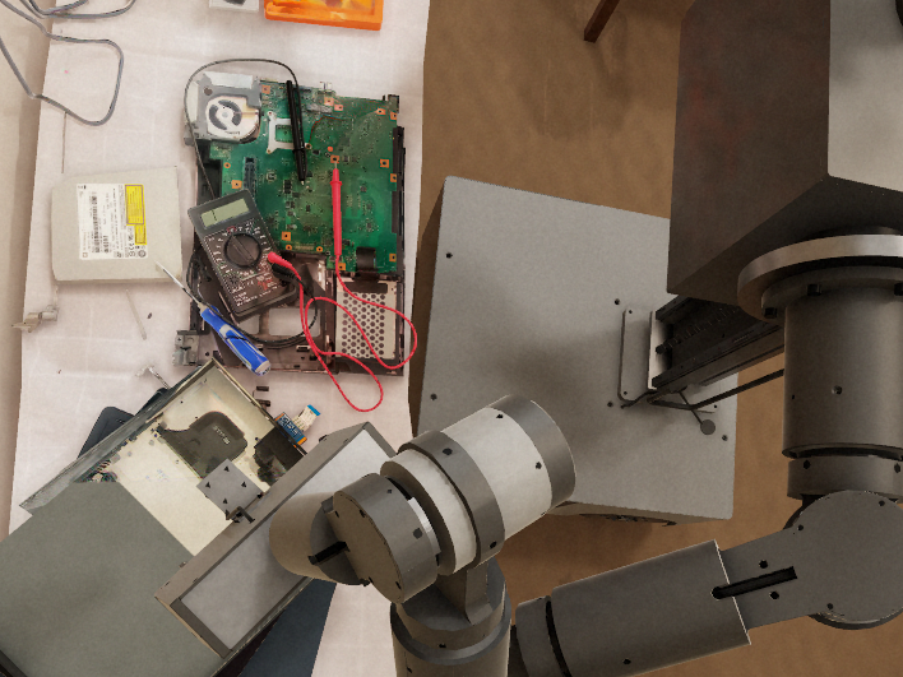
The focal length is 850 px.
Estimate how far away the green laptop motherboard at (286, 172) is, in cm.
94.3
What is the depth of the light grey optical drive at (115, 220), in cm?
95.1
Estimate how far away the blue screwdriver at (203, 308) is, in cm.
92.0
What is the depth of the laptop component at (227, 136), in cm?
91.9
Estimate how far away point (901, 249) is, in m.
0.572
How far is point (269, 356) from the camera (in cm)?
93.1
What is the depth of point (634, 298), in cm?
152.6
